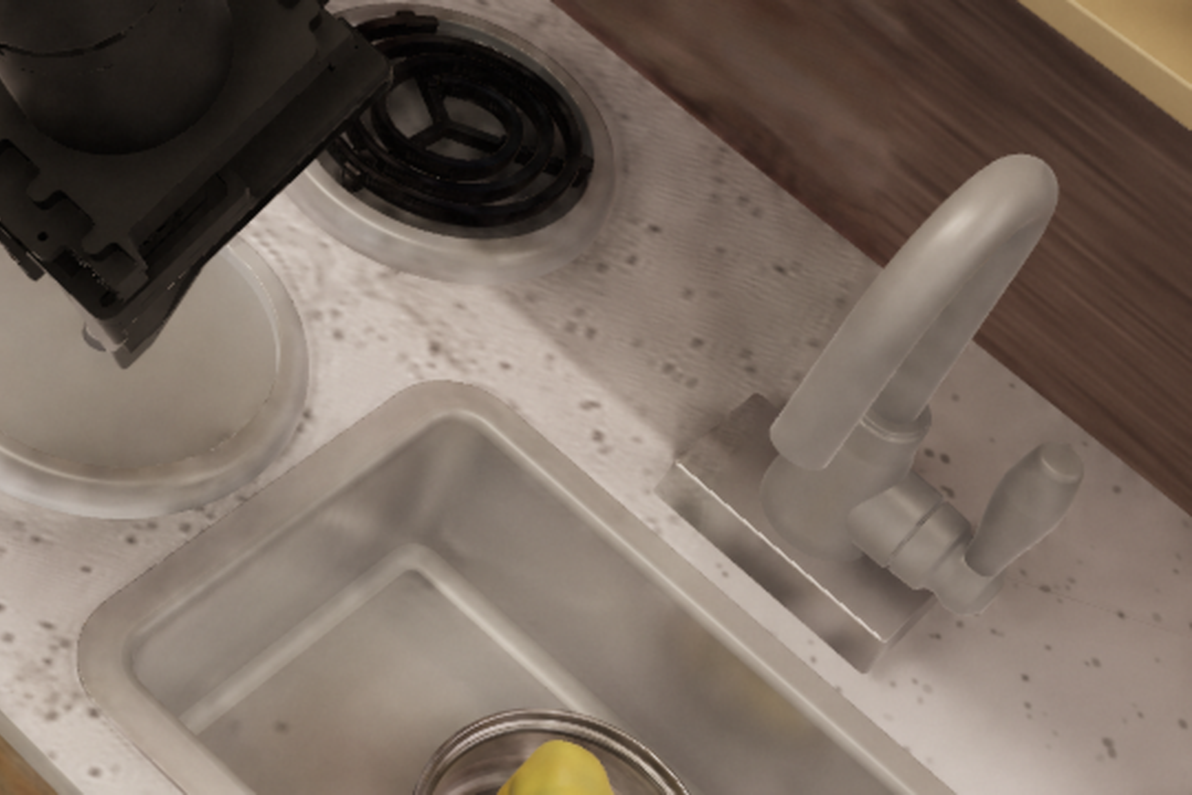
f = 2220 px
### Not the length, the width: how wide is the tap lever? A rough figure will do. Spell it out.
Two centimetres.

